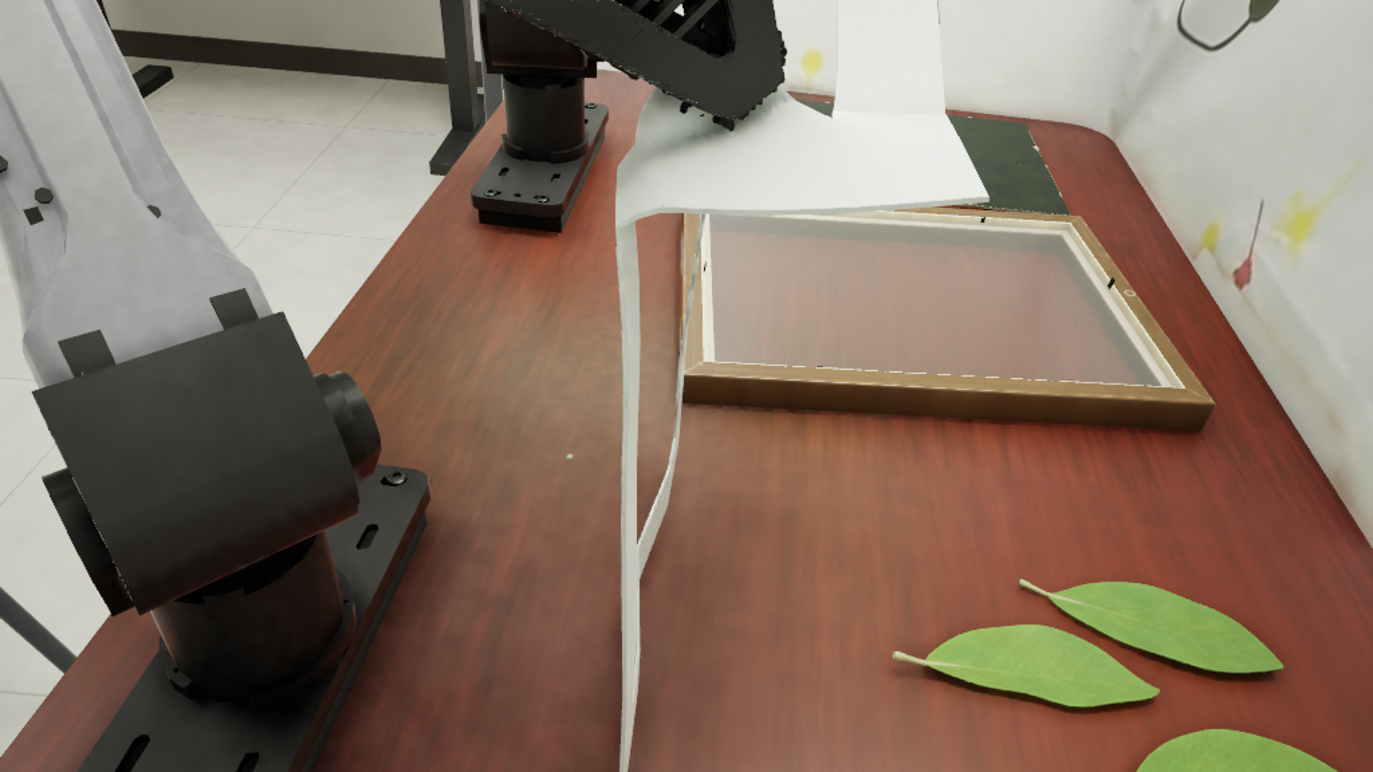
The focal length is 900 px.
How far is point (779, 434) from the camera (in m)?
0.514
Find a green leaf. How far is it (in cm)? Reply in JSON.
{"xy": [1067, 672], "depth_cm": 39.9}
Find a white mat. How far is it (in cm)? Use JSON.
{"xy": [712, 173], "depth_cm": 18.6}
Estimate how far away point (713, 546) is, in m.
0.445
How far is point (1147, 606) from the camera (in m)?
0.431
